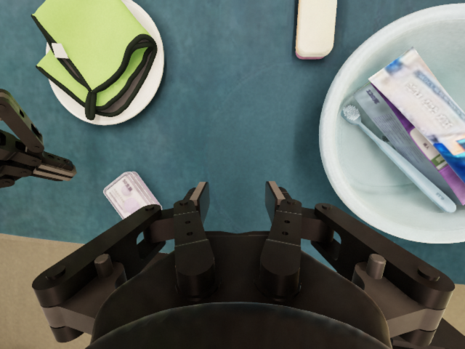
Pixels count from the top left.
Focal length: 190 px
The distance from the camera to the spot at pixel (x=49, y=90) is 33.8 cm.
The spot at pixel (x=49, y=90) lies to the gripper's left.
The along-axis distance from the fingertips to the green folded cloth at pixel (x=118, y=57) works out to 18.5 cm.
The side offset from the fingertips to the green folded cloth works out to 18.3 cm left.
In the wrist camera view, aligning the jaws with the white plate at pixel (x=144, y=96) takes a move of 15.0 cm left and 9.0 cm up.
The gripper is lined up with the light blue toothbrush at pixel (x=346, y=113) once it moves 16.1 cm right and 6.3 cm up.
